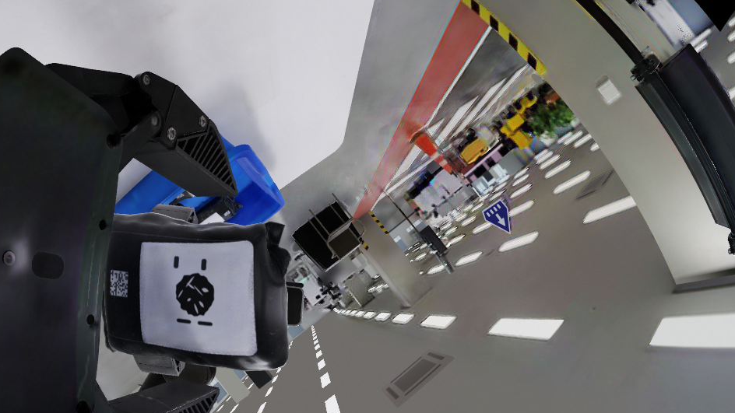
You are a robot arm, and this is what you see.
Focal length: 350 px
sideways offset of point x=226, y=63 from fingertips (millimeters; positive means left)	76
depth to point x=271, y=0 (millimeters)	293
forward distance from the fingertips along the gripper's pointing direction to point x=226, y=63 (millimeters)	96
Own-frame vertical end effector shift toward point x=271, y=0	up
